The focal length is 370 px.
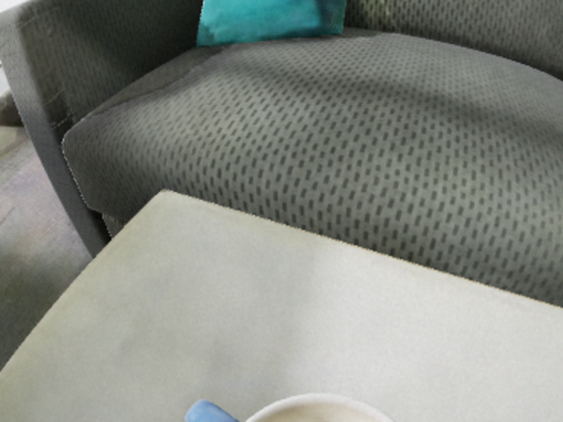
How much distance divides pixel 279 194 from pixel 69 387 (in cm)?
24.5

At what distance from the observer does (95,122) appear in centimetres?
46.0

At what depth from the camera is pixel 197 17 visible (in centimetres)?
68.6

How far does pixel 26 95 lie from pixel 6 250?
2.238 feet

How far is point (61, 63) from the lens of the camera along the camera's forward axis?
443 mm

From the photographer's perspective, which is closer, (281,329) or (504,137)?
(281,329)

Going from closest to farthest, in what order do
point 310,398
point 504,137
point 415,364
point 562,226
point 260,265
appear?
point 310,398
point 415,364
point 260,265
point 562,226
point 504,137

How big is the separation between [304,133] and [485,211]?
189mm

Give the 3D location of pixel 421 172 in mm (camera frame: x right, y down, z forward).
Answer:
(127, -36, 321)

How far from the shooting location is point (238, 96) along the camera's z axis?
1.392ft

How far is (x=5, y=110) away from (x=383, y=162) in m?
1.731

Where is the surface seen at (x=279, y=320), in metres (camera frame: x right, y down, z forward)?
(-0.001, 0.062, 0.205)

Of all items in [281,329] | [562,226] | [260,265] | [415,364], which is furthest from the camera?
[562,226]

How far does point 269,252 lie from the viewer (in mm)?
245

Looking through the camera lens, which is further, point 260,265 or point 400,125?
point 400,125

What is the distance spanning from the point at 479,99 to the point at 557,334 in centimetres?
33.0

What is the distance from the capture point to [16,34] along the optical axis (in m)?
0.377

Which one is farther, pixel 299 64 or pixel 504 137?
pixel 299 64

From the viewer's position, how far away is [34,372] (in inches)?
7.11

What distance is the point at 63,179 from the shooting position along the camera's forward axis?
554mm

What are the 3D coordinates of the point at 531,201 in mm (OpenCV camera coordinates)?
(228, -11, 287)

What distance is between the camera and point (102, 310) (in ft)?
0.708

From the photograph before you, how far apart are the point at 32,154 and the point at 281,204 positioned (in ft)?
4.667
